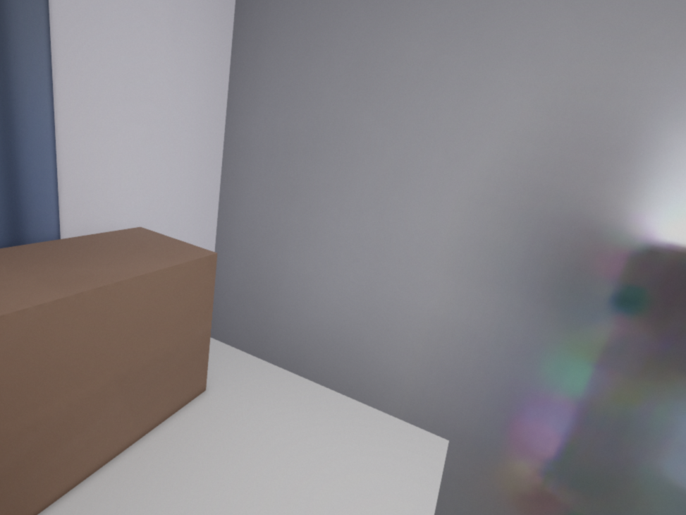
From the viewpoint of this photo, point (365, 68) is 0.979 m away.
The camera is separated from point (682, 91) by 0.749 m.
The Euclidean distance from point (497, 463) to point (424, 302) measures 0.512 m.
The depth of point (424, 302) is 1.049 m.
